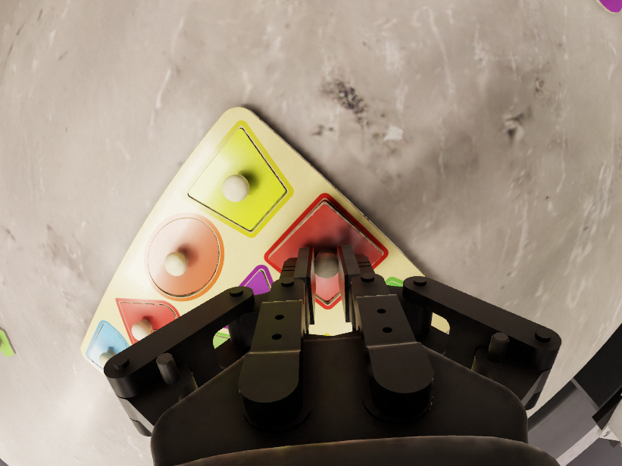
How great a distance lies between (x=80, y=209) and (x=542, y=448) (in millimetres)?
797

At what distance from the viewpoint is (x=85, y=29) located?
13.2 cm

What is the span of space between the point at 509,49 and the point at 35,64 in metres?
0.299

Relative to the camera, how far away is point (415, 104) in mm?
147

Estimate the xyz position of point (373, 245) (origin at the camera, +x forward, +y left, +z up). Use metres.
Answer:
(0.156, -0.031, -0.006)

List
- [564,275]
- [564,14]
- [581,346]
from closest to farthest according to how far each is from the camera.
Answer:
[564,14]
[564,275]
[581,346]

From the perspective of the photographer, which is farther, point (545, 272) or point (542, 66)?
point (545, 272)

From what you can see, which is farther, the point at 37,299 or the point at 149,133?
the point at 37,299

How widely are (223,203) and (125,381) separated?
0.346 ft

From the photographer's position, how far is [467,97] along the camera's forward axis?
5.66 inches

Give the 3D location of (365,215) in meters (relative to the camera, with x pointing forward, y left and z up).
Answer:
(0.165, -0.029, 0.009)

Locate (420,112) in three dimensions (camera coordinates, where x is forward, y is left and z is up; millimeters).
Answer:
(148, -55, 63)

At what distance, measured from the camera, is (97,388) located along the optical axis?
21.3cm

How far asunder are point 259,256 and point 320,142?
0.219ft

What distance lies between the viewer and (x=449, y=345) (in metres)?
0.090

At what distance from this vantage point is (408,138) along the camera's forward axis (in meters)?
0.152

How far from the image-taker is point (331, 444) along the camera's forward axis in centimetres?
2.5

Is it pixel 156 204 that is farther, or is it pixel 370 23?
pixel 156 204

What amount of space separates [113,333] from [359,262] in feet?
0.580

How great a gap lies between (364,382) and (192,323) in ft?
0.181

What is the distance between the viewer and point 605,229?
0.162 meters

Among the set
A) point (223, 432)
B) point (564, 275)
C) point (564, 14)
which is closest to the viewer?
point (223, 432)

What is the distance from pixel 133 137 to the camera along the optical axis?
153mm
